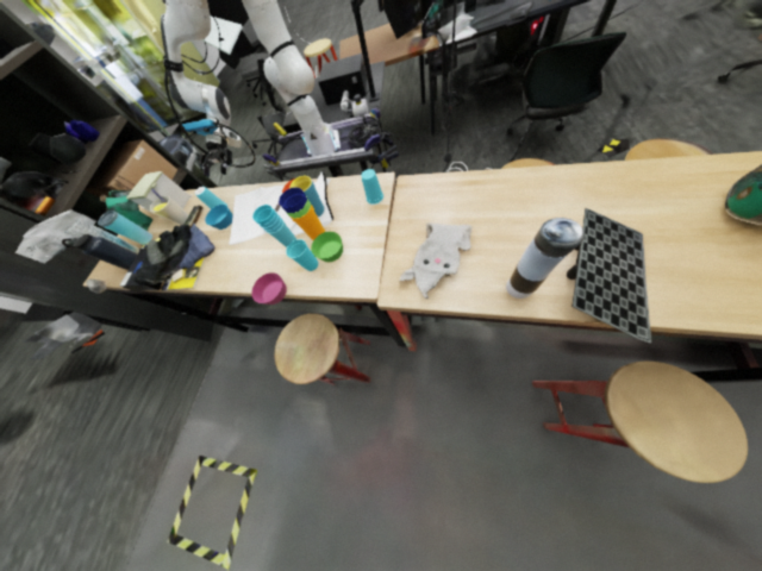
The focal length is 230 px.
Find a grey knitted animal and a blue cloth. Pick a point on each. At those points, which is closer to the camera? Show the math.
Grey knitted animal: at (431, 257), depth ≈ 75.8 cm
Blue cloth: at (205, 245), depth ≈ 98.1 cm
Comparison: 75.8 < 98.1
Closer: grey knitted animal
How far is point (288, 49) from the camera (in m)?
0.834
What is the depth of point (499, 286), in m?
0.691
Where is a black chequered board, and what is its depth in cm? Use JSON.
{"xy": [618, 271], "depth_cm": 61.3}
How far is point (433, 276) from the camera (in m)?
0.735
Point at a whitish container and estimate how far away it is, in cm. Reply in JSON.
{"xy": [163, 184], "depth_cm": 110.3}
